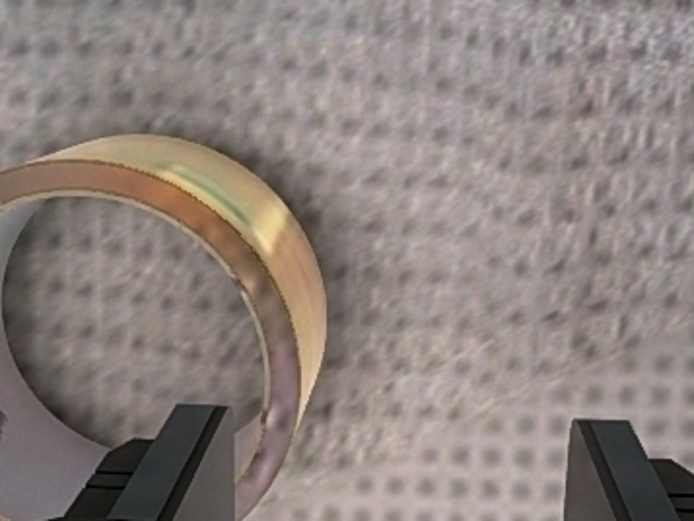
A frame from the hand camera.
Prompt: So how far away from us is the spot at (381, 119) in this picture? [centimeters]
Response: 27.7

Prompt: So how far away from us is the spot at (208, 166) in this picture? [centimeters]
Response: 26.1

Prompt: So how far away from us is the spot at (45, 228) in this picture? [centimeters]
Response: 28.8

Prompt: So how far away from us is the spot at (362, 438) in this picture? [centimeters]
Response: 29.5

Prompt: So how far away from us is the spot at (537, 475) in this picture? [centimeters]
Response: 29.4

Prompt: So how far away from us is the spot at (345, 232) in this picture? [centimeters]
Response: 28.3

